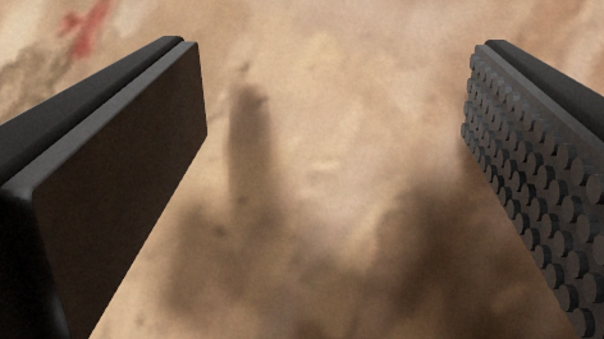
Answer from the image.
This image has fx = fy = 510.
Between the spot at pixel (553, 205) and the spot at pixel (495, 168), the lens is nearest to the spot at pixel (553, 205).
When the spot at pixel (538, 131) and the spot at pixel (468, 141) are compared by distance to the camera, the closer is the spot at pixel (538, 131).
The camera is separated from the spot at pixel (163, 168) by 8.2 centimetres.
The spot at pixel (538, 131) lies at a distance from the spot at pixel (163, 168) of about 5.6 centimetres.
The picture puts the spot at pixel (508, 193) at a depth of 7.8 centimetres.
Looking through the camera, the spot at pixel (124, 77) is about 7.7 centimetres away.
